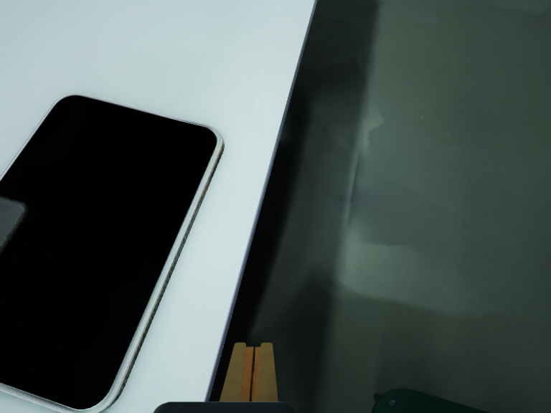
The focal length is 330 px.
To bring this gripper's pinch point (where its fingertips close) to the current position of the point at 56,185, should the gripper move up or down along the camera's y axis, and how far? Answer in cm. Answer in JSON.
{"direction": "up", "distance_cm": 7.5}

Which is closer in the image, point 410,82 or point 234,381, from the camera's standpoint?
point 234,381

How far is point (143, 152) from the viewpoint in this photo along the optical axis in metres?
0.286

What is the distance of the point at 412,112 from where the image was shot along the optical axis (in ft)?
4.115

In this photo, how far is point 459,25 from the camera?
1.460 metres

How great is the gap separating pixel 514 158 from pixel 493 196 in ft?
0.627

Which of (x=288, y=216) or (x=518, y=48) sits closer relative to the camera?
(x=288, y=216)

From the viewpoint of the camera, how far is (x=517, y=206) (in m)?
1.100

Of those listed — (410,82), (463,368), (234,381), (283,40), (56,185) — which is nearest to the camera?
(234,381)

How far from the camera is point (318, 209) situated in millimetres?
1082

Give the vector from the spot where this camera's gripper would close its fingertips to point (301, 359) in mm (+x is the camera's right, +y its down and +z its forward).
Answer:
(80, 362, 774)

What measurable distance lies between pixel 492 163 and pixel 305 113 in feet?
2.273

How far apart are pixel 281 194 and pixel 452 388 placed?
730mm

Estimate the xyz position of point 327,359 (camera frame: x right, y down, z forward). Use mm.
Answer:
(143, 420, 899)

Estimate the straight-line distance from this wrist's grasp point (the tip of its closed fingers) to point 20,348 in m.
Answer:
0.194

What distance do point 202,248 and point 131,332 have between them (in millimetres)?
75

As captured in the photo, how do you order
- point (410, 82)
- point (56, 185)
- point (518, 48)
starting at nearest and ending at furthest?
point (56, 185) < point (410, 82) < point (518, 48)

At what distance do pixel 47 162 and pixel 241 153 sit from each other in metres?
0.165

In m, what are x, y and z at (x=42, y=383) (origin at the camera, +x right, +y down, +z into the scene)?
(-0.151, 0.115, 0.213)

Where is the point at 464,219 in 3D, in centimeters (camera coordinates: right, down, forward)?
(62.1, 4.1, 107.7)

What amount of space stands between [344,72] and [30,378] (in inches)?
54.02

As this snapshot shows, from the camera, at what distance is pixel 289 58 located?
1.127 ft

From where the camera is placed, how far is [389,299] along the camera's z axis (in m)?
0.968

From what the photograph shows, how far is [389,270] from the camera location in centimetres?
100.3

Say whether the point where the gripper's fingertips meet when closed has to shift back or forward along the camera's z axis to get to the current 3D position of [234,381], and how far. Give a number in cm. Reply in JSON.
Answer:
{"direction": "back", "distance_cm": 1.7}

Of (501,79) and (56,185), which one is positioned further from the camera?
(501,79)

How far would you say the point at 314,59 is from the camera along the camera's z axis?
1.361m
